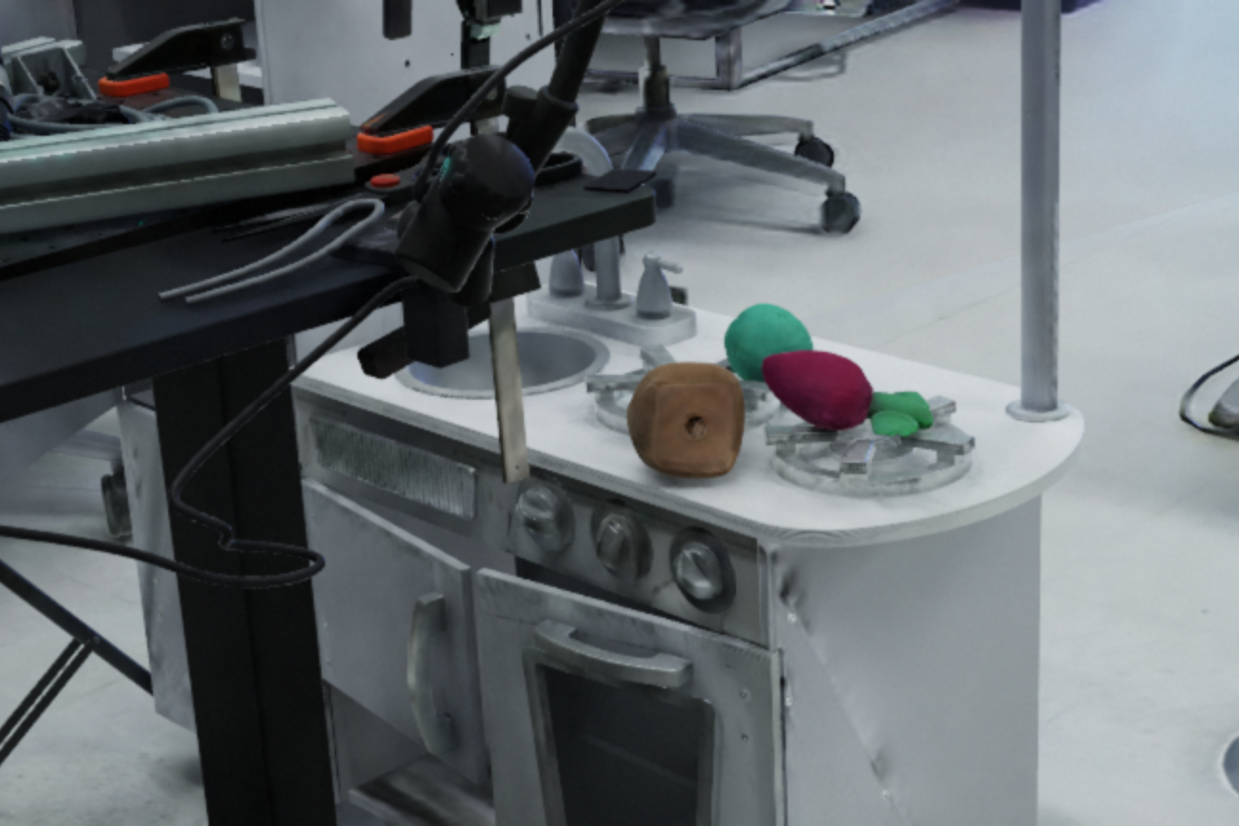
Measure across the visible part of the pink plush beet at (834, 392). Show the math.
Physical size ≈ 11.7 cm
Endpoints: (761, 363), (926, 430)
Apparent size = sqrt((926 - 761)^2 + (430 - 363)^2) = 178 px
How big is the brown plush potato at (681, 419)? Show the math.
Physical size ≈ 7.7 cm
Endpoints: (627, 419), (745, 419)
Apparent size = 745 - 627 = 118 px
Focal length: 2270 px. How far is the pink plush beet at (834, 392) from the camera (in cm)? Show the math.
Depth = focal length * physical size / apparent size = 2270 * 11.7 / 178 = 149.2 cm
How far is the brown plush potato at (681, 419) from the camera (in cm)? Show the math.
Depth = focal length * physical size / apparent size = 2270 * 7.7 / 118 = 148.1 cm
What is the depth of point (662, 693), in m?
1.515
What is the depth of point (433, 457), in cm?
164.4
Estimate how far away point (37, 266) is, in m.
1.101
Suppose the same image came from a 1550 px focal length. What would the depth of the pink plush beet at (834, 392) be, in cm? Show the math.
Depth = focal length * physical size / apparent size = 1550 * 11.7 / 178 = 101.9 cm
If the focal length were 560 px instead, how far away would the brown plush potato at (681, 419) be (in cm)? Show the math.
Depth = focal length * physical size / apparent size = 560 * 7.7 / 118 = 36.5 cm
